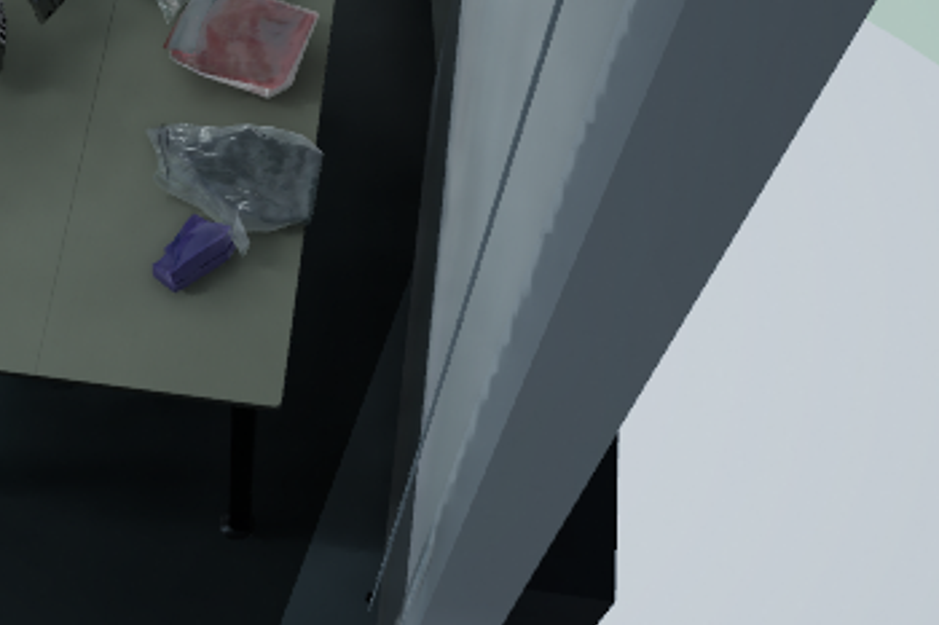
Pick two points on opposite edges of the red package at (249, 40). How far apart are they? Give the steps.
Physical span ≈ 23.6 cm
Opposite edges: (179, 15), (302, 59)
Span in the image = √((302 - 179)² + (59 - 15)²) = 131 px
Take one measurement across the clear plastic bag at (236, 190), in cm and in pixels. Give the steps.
Physical span ≈ 26.2 cm
Opposite edges: (160, 190), (315, 190)
Span in the image = 315 - 160 = 155 px
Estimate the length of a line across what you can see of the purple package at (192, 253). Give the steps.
Physical span ≈ 13.8 cm
Opposite edges: (162, 284), (222, 224)
Span in the image = √((222 - 162)² + (284 - 224)²) = 85 px
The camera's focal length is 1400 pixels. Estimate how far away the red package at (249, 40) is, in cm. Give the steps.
Distance = focal length × physical span / span in the image = 1400 × 23.6 / 131 = 252.2 cm
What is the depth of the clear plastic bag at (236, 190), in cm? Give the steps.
Distance = focal length × physical span / span in the image = 1400 × 26.2 / 155 = 236.6 cm
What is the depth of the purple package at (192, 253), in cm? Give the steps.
Distance = focal length × physical span / span in the image = 1400 × 13.8 / 85 = 227.3 cm
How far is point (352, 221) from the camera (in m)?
3.308
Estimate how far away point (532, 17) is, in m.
1.563
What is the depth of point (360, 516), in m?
2.950
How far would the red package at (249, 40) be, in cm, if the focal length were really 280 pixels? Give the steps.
Distance = focal length × physical span / span in the image = 280 × 23.6 / 131 = 50.4 cm
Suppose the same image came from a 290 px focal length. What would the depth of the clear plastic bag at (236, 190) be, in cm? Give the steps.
Distance = focal length × physical span / span in the image = 290 × 26.2 / 155 = 49.0 cm
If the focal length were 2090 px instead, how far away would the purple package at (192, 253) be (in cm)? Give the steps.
Distance = focal length × physical span / span in the image = 2090 × 13.8 / 85 = 339.3 cm
